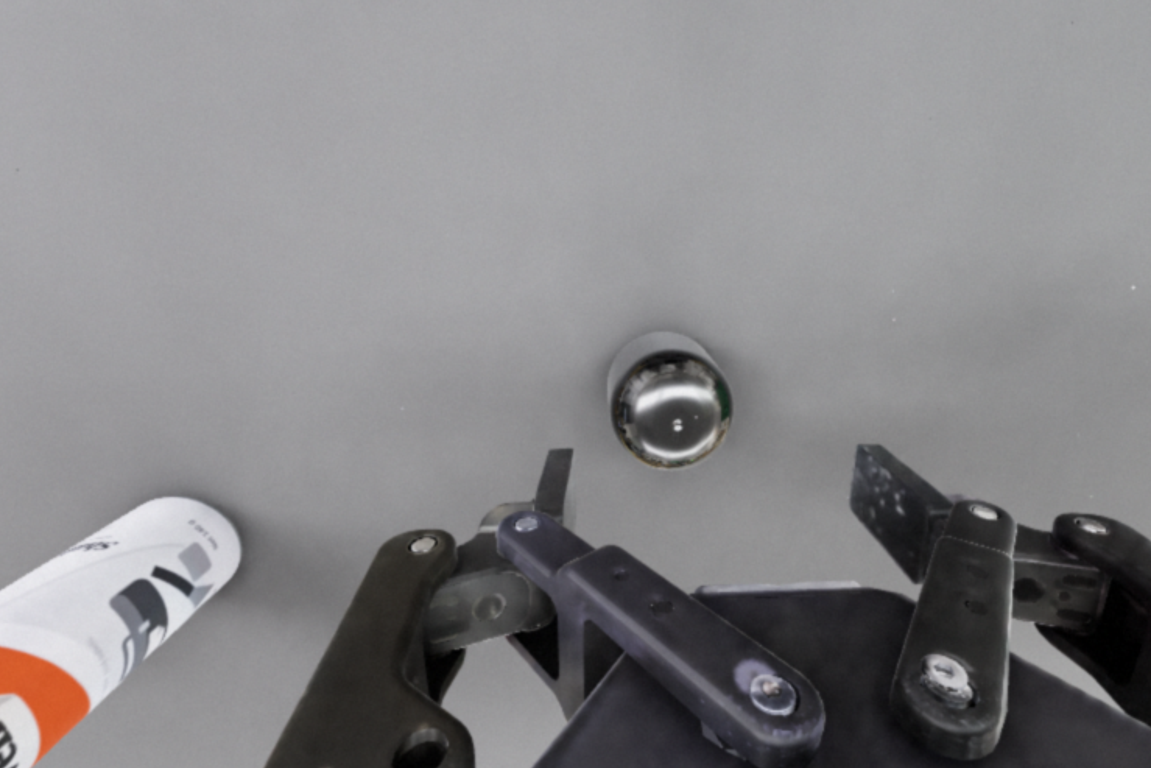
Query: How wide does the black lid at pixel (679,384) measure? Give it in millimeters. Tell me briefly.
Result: Maybe 50 mm.
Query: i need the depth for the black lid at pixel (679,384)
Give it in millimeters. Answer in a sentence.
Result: I'd estimate 201 mm.
